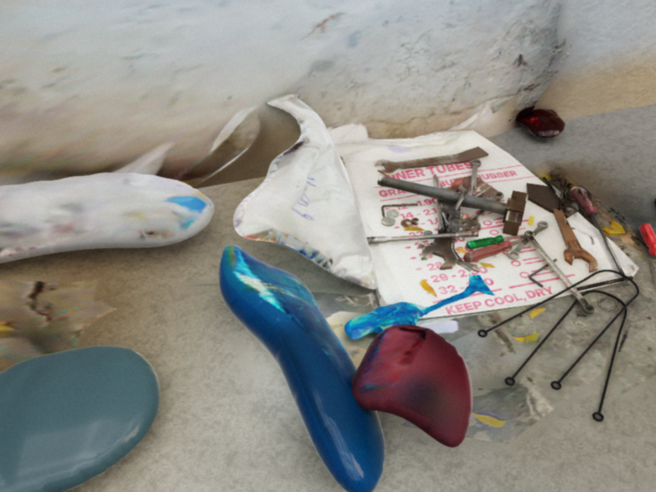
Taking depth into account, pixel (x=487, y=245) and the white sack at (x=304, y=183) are 37.2 centimeters apart.
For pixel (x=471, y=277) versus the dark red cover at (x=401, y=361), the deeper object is pixel (x=471, y=277).
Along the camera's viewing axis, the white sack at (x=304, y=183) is 111.7 centimeters out.
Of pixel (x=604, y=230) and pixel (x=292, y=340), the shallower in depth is pixel (x=292, y=340).
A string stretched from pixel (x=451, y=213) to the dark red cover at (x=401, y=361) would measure 48.1 centimeters.
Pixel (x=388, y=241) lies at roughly 117.6 centimeters from the camera.
